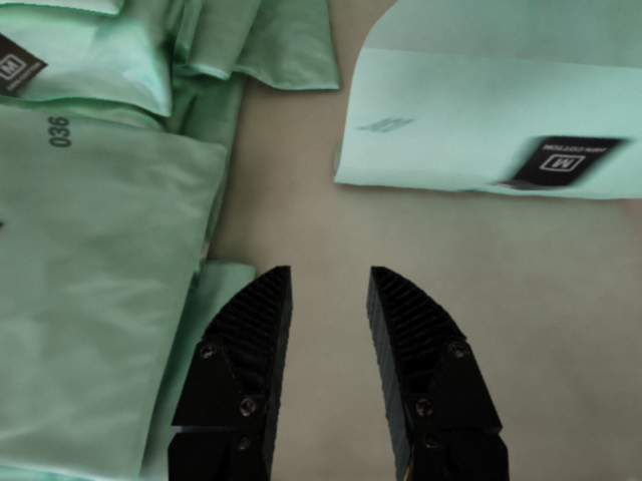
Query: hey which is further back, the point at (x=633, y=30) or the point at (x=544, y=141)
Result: the point at (x=544, y=141)
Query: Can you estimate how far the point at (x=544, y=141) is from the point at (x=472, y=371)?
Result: 18.2 centimeters
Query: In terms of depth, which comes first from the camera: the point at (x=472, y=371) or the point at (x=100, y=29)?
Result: the point at (x=472, y=371)
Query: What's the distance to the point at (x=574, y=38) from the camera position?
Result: 16.6 centimeters
